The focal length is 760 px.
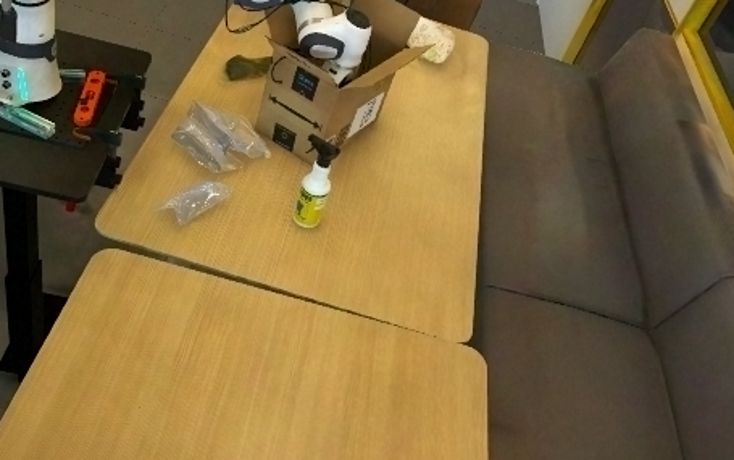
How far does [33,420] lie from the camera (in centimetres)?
134.2

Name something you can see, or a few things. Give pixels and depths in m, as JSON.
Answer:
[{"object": "plastic air pillow bag", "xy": [225, 134], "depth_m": 1.855}, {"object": "white spray bottle", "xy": [316, 192], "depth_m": 1.796}, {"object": "spirit level", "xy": [81, 118], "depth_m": 1.710}, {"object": "clear plastic packaging", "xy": [194, 205], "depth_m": 1.775}]

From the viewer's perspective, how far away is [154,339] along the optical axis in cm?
153.1

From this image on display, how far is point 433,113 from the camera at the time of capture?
2397 millimetres

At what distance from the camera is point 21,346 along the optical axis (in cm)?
235.3

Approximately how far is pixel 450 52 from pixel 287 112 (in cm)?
93.1

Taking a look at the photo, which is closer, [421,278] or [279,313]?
[279,313]

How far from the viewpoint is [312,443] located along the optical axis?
1.47 m

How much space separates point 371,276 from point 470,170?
581mm

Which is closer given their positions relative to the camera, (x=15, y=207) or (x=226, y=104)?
(x=15, y=207)

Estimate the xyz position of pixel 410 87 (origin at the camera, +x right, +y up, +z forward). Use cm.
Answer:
(14.2, 46.3, 246.9)

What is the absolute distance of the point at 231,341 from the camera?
158.1cm

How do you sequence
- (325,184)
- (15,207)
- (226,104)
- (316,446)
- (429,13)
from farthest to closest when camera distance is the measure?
1. (429,13)
2. (226,104)
3. (15,207)
4. (325,184)
5. (316,446)

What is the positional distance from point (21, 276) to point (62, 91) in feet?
2.11

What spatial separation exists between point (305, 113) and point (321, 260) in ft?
1.35

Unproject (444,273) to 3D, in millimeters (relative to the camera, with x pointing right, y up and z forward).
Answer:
(192, -108, 1901)

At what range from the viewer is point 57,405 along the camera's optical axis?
1374mm

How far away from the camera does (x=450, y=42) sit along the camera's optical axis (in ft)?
8.49
